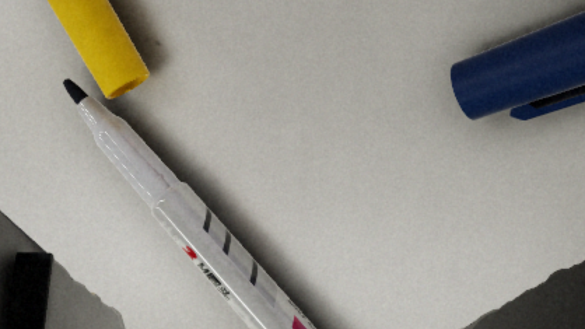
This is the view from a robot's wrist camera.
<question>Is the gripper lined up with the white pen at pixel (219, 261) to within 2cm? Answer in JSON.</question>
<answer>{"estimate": false}</answer>
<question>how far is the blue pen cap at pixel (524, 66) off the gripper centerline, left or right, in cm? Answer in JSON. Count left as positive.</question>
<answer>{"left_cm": -4.4}</answer>
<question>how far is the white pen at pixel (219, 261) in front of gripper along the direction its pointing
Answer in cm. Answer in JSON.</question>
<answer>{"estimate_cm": 7.9}</answer>
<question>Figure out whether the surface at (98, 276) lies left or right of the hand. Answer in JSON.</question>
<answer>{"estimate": "left"}</answer>
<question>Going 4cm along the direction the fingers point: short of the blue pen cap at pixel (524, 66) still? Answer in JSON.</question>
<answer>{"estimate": true}</answer>
